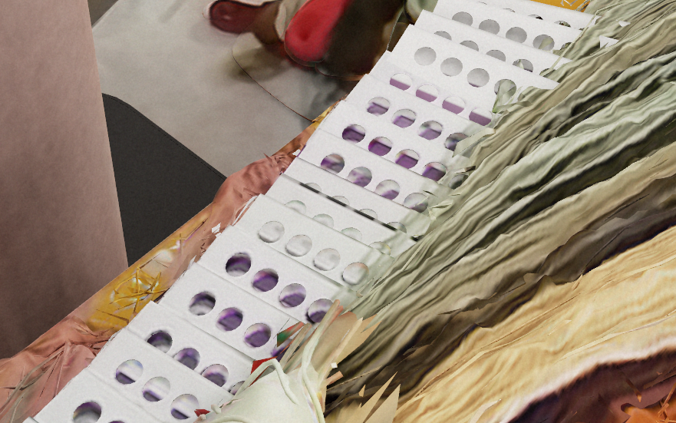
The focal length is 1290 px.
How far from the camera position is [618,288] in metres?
0.456

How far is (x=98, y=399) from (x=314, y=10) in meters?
1.003

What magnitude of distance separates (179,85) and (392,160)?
0.915 metres

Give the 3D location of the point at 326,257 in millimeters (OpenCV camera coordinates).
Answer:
(-5, 18, 508)

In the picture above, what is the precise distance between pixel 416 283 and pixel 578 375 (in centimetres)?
7.3

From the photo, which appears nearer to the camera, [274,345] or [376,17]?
[274,345]

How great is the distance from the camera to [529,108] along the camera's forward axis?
0.562 meters

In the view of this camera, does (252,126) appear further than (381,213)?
Yes

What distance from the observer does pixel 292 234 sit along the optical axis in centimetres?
51.3

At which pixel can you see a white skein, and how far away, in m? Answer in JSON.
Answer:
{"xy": [258, 408], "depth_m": 0.415}

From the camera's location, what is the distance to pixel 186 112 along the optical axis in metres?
1.403

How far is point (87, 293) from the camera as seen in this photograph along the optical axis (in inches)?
27.47

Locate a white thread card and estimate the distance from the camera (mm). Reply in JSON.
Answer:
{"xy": [368, 197], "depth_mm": 525}

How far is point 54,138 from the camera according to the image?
604 mm

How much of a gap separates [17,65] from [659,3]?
30.8cm

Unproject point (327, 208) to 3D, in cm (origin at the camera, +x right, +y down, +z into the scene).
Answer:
(-0.4, -0.1, 52.1)

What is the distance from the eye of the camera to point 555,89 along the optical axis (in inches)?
22.42

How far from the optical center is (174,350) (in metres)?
0.478

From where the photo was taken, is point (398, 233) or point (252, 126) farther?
point (252, 126)
